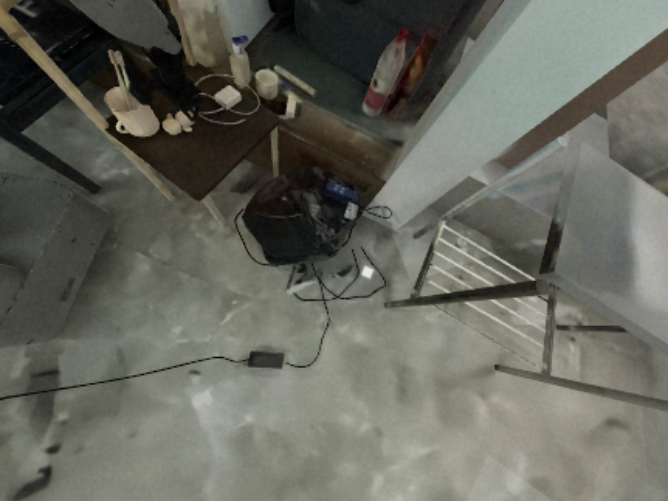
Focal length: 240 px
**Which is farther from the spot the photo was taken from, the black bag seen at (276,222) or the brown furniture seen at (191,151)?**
The black bag.

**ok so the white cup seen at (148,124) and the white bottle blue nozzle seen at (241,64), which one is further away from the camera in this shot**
The white bottle blue nozzle.

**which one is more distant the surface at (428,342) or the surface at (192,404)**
The surface at (428,342).

